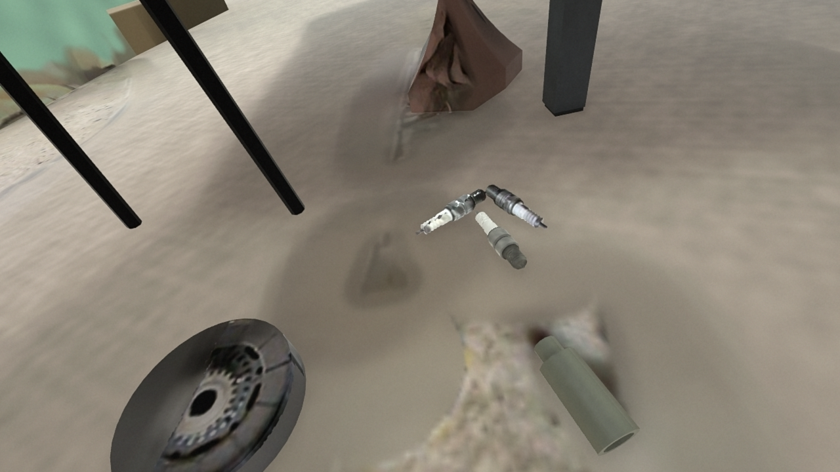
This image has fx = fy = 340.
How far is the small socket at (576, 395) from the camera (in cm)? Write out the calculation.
Physical size ≈ 2.5 cm
Opposite edges: (563, 405), (599, 379)
Apparent size = √((599 - 563)² + (405 - 379)²) = 44 px
Distance from the camera = focal length × physical size / apparent size = 340 × 2.5 / 44 = 19.3 cm
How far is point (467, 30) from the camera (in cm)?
48.6
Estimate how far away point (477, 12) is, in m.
0.503
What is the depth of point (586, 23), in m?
0.386
